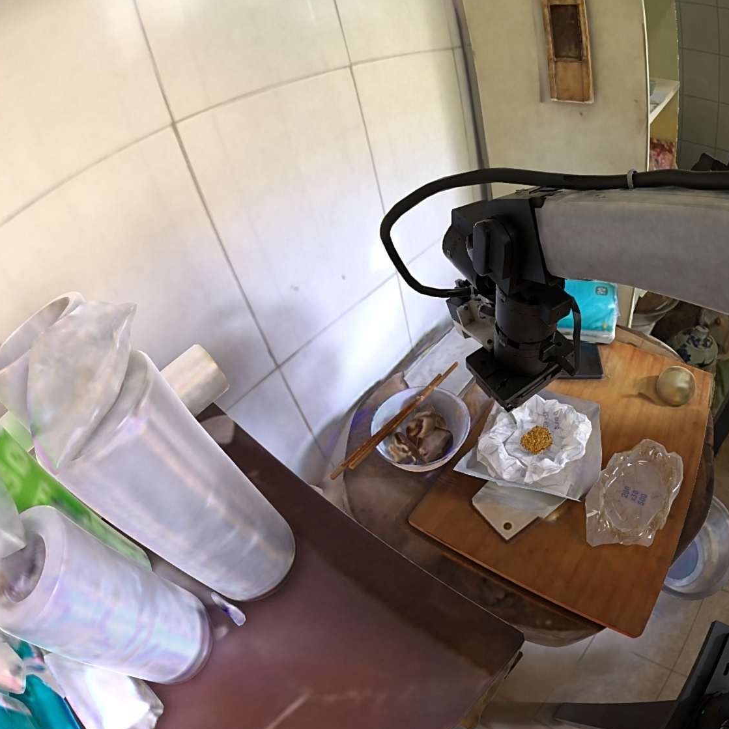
Check: the long brown wooden slab at (572, 81) nearer than 240 millimeters to camera? Reply YES or NO.
NO.
how about the short plastic roll at (34, 569), is it farther than 70 millimeters from the camera
Reply YES or NO.
YES.
Give an estimate of the distance between the long brown wooden slab at (572, 81) and the short plastic roll at (34, 569).
793 millimeters.
What's the depth of the spot at (91, 695) in this frame?
151 millimeters.
Please identify which of the spot at (79, 495) and the spot at (612, 337) is nearest the camera.
The spot at (79, 495).
What's the depth to the spot at (604, 248)?
186 millimeters.
Find which of the spot at (714, 437) and the spot at (50, 391) lies farther from the camera.
The spot at (714, 437).
Between the spot at (91, 695) and the spot at (612, 337), what's the distance?
750 millimeters.
